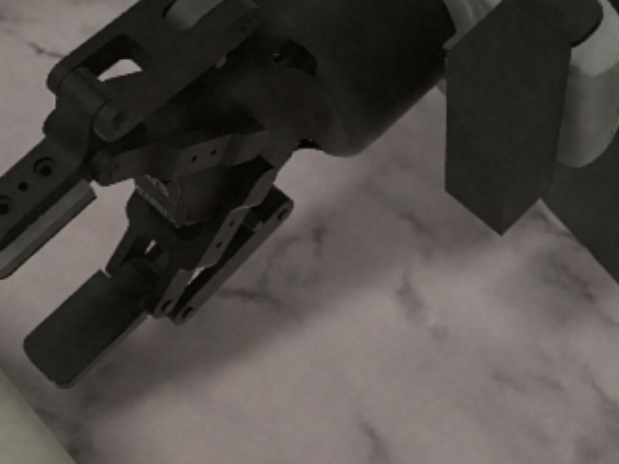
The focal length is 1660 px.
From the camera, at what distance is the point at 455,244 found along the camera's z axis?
650 millimetres

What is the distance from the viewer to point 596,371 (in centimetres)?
62.3

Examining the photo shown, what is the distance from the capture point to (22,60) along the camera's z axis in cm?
67.0

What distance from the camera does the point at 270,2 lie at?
1.626 feet

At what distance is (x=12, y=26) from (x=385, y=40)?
23.2cm

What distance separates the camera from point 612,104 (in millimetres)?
505

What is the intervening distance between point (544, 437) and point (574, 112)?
144 mm

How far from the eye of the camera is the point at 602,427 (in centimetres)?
60.8

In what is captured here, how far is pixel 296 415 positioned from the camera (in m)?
0.587

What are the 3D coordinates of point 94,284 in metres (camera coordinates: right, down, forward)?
(-0.072, 0.017, 0.549)

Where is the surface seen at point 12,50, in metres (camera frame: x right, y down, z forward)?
(-0.121, -0.074, 0.673)

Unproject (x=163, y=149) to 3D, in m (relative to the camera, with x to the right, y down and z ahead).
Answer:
(-0.042, -0.024, 0.472)

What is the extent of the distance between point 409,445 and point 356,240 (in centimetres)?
9.1

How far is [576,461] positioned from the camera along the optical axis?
1.958 ft

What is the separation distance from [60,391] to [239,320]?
0.073 m

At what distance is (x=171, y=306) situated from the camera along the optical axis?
21.73 inches

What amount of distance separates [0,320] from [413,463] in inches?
6.10
